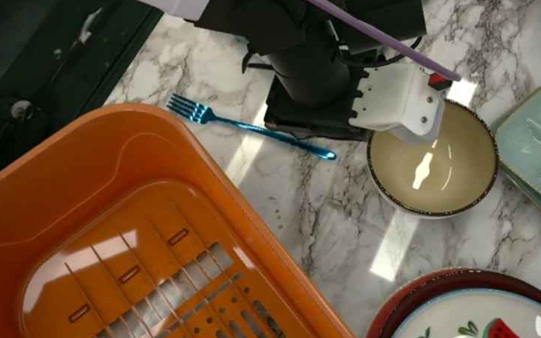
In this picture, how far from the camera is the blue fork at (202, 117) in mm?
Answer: about 651 millimeters
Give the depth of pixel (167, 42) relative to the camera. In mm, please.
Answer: about 696 millimeters
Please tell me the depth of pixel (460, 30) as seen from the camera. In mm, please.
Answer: about 660 millimeters
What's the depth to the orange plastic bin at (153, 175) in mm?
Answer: about 590 millimeters
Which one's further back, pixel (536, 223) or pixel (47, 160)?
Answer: pixel (536, 223)
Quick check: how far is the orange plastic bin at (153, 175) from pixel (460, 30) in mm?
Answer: about 413 millimeters
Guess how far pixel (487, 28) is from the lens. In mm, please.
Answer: about 657 millimeters
